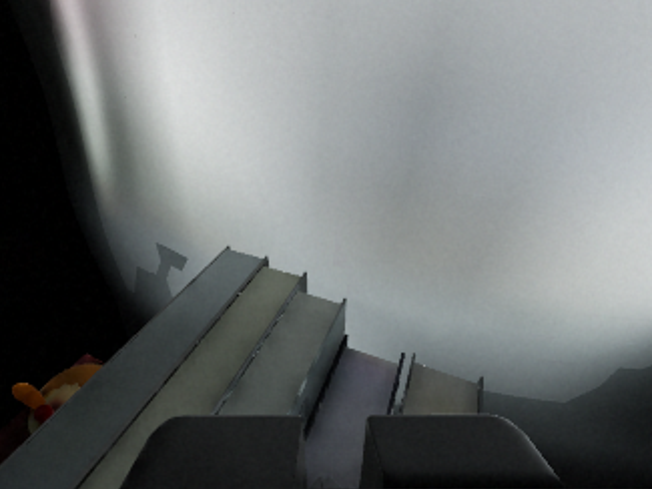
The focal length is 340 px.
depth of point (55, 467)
12.2 cm
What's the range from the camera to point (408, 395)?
17.4 cm
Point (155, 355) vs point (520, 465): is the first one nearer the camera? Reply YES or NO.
NO
